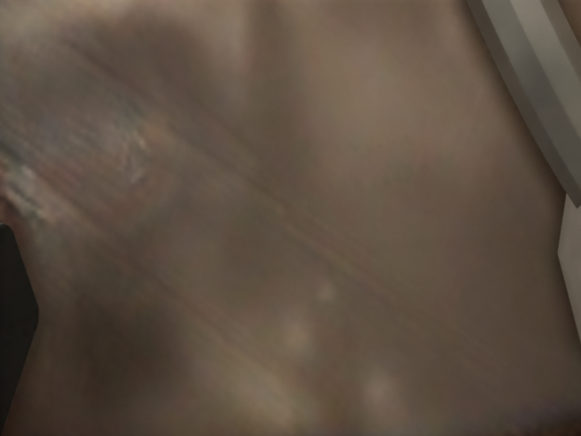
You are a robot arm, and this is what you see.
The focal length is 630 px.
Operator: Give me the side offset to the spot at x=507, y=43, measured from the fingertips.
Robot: Right by 0.8cm
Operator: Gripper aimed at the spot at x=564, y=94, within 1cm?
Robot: No
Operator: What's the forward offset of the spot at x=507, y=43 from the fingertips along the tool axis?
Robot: Approximately 1.0cm
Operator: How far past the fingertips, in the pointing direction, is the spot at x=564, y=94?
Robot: Approximately 0.6cm
